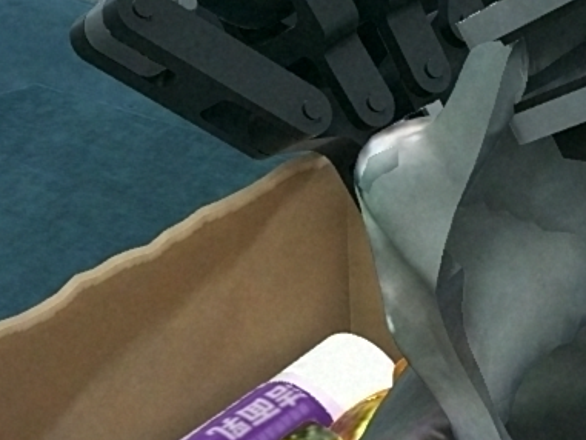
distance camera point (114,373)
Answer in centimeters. 48 cm
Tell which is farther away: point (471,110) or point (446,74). point (446,74)
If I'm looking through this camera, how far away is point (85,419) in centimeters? 47 cm
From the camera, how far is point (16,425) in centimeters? 46 cm
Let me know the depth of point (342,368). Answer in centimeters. 50 cm
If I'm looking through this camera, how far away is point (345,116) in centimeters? 47 cm
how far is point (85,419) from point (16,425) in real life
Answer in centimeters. 2 cm
